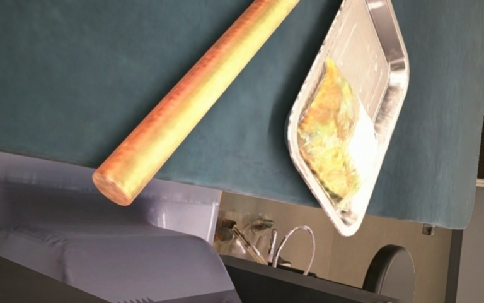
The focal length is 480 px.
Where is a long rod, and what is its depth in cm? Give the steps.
Position in the image: (206, 76)
Edge pixels: (181, 79), (211, 106)
Size in pixels = √((211 - 181)² + (106 - 79)²) = 40 px
True size ≈ 2.5 cm
Distance = focal length · true size / size in pixels = 480 · 2.5 / 40 = 30.0 cm
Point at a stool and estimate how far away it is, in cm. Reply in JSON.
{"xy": [388, 279], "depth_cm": 122.0}
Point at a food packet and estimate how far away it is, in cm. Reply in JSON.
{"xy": [326, 141], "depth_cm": 42.9}
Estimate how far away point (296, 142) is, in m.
0.40
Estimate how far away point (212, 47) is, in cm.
32.5
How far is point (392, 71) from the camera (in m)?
0.60
